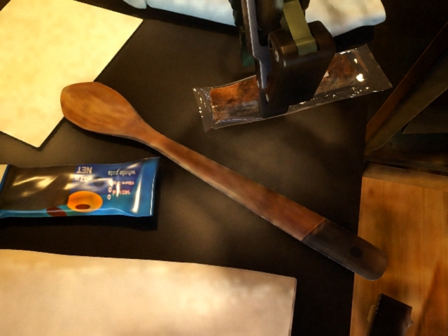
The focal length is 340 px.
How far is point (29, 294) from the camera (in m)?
0.22
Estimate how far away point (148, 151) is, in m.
0.28
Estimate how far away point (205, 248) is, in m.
0.24
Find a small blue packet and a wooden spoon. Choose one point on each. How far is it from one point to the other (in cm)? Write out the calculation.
Small blue packet: at (24, 188), depth ~ 25.7 cm
Wooden spoon: at (103, 113), depth ~ 29.8 cm
Gap in the image plane ~ 7.9 cm
Depth gap = 29.8 - 25.7 = 4.1 cm
Straight-line distance = sqrt(gap in the image plane**2 + depth gap**2) = sqrt(7.9**2 + 4.1**2) = 8.9 cm
